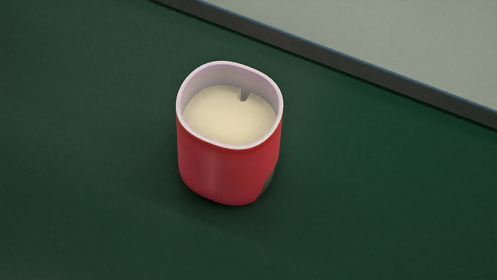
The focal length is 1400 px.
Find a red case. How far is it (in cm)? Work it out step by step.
Position in the image: (240, 139)
Edge pixels: (176, 128), (280, 138)
Apparent span = sqrt((280 - 176)^2 + (138 - 128)^2) = 104 px
Actual span ≈ 3.0 cm
Depth = focal length * actual span / apparent span = 1400 * 3.0 / 104 = 40.4 cm
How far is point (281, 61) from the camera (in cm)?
44.4
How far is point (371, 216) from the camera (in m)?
0.418
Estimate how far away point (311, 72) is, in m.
0.442
